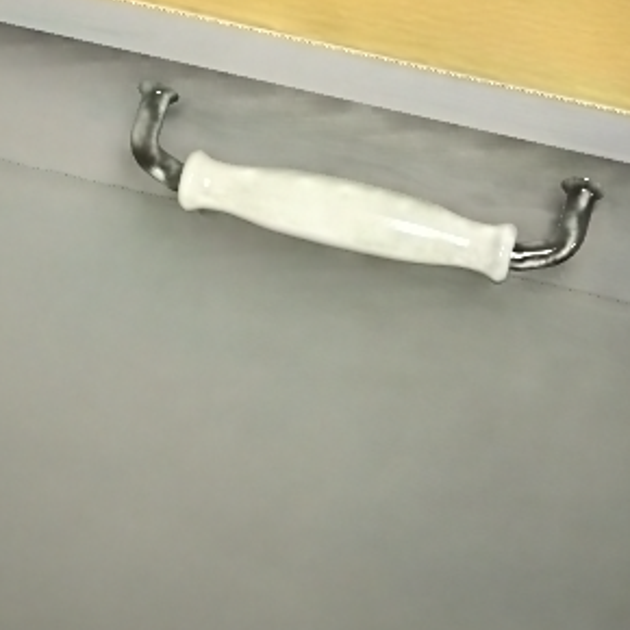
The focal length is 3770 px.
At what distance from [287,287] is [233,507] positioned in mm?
203

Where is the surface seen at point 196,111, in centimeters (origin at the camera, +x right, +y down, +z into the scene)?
(-3.5, -6.1, 113.3)

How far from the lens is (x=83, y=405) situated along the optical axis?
1.36 m

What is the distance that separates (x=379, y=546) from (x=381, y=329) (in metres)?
0.19

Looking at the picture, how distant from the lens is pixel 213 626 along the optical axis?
154.0 cm

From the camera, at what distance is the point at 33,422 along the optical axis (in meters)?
1.39

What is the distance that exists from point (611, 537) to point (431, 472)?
7.0 cm

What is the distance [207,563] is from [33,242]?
0.26 m

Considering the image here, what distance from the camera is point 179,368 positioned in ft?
4.31

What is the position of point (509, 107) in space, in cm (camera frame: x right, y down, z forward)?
(5.4, -5.7, 103.8)

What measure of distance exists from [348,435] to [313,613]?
18.6cm

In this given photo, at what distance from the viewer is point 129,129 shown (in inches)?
45.46

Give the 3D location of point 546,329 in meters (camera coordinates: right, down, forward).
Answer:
(0.074, 0.005, 1.209)

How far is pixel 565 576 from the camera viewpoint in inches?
54.86

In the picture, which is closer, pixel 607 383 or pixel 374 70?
pixel 374 70

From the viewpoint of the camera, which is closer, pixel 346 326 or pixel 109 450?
pixel 346 326

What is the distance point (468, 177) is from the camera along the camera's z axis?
3.693ft

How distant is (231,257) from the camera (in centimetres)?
122.2

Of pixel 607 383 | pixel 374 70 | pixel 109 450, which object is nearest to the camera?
pixel 374 70

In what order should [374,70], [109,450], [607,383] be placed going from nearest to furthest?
1. [374,70]
2. [607,383]
3. [109,450]

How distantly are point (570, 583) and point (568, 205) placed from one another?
0.32 m

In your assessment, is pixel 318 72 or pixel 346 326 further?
pixel 346 326

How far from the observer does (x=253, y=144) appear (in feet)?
3.75
